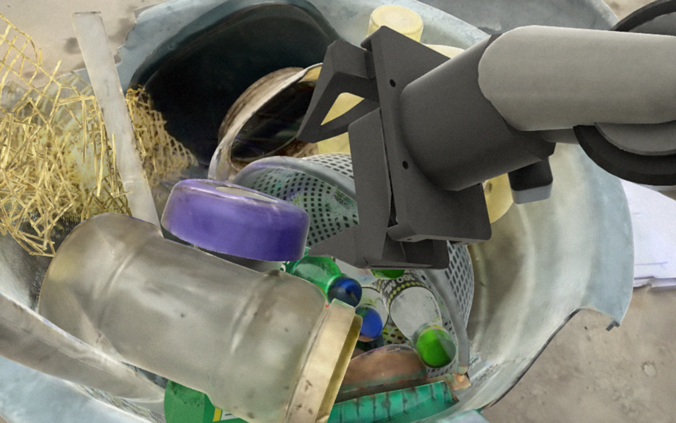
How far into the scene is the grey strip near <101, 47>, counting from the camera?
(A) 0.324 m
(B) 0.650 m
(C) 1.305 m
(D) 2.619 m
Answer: A
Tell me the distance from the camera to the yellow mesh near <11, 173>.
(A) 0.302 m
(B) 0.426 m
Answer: A
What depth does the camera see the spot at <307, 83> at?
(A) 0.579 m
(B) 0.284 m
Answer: A
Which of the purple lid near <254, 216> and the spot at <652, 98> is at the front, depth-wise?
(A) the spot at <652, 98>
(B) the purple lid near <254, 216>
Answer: A
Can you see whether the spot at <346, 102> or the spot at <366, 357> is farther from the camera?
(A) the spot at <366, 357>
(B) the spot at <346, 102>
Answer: B
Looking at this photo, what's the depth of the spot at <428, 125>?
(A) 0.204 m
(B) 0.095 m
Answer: A
